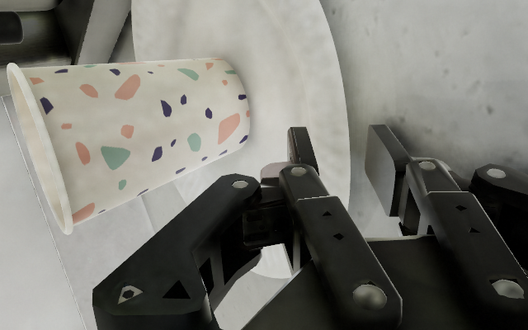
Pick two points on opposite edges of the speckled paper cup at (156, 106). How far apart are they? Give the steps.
Physical size ≈ 13.1 cm
Endpoints: (29, 152), (238, 77)
Size in the image = sqrt((238 - 29)^2 + (152 - 77)^2) = 222 px
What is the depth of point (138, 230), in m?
0.493
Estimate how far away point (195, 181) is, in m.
0.324
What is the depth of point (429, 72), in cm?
14.6
